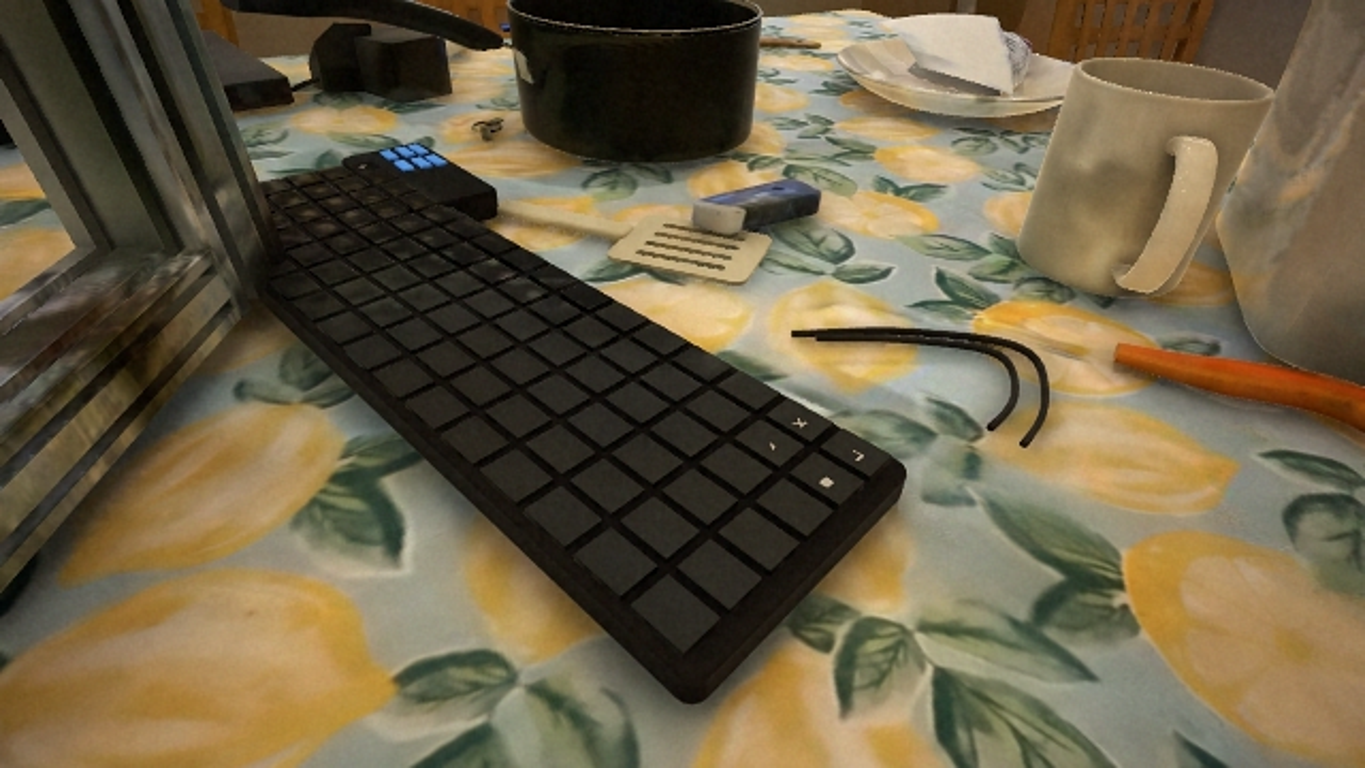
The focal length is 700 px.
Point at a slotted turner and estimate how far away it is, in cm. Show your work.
Position in the image: (743, 254)
Edge pixels: (496, 213), (760, 262)
Span in pixels = sqrt((760 - 496)**2 + (262 - 213)**2) = 269 px
Physical span ~ 15.7 cm
Distance from the camera = focal length * physical span / span in pixels = 700 * 15.7 / 269 = 40.9 cm
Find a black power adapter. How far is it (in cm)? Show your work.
Position in the image: (402, 60)
Edge pixels: (370, 93), (378, 28)
Span in pixels = sqrt((378 - 370)**2 + (93 - 28)**2) = 65 px
Physical span ~ 5.4 cm
Distance from the camera = focal length * physical span / span in pixels = 700 * 5.4 / 65 = 58.2 cm
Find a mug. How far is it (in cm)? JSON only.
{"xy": [1129, 124], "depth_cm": 31.7}
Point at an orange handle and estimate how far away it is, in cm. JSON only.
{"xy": [1229, 374], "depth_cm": 29.0}
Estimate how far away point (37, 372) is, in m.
0.217
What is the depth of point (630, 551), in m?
0.197
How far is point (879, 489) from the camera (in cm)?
22.5
